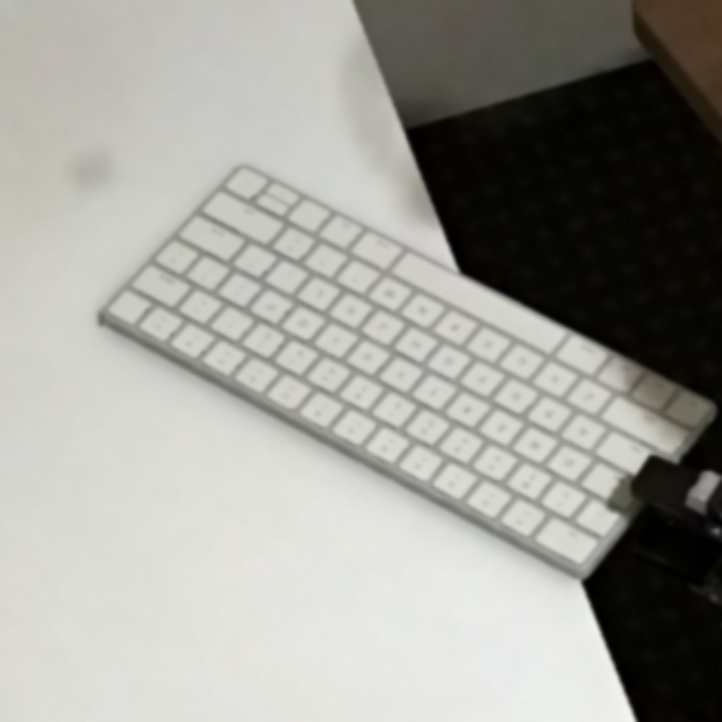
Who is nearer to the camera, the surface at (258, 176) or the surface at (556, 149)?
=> surface at (258, 176)
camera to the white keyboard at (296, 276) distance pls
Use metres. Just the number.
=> 1.96
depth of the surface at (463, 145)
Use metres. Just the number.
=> 3.21
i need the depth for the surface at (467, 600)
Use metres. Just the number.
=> 1.84
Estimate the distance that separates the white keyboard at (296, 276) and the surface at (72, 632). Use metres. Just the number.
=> 0.22
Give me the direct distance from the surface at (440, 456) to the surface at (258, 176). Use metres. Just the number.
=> 0.20
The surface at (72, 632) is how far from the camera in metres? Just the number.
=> 1.85
